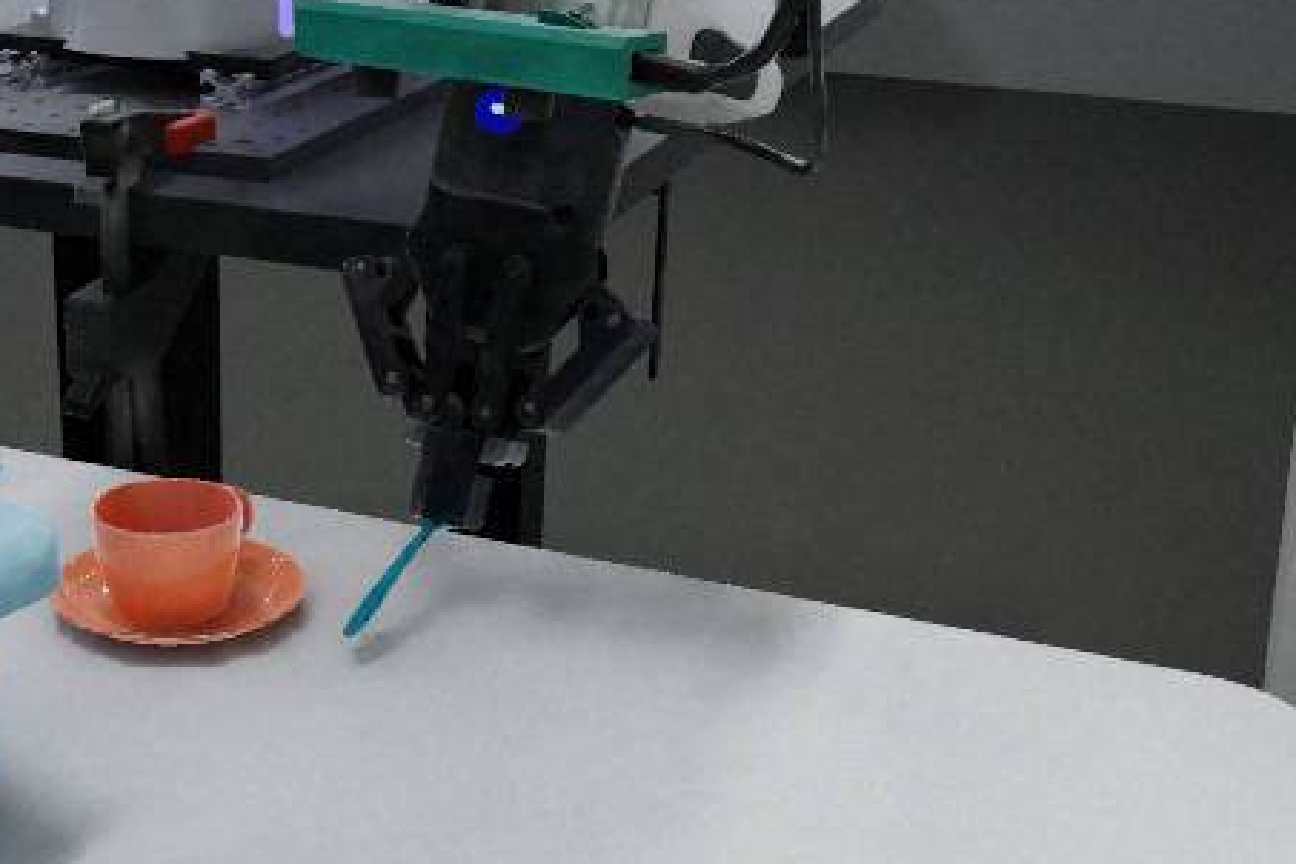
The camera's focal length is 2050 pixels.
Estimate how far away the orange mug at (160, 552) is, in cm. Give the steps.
Real span ~ 5.2 cm
Edge pixels: (97, 552), (237, 552)
Apparent span = 237 - 97 = 140 px
Depth = focal length * real span / apparent span = 2050 * 5.2 / 140 = 76.1 cm
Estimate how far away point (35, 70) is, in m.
1.116
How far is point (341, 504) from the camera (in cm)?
259.5
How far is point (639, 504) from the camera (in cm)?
261.4
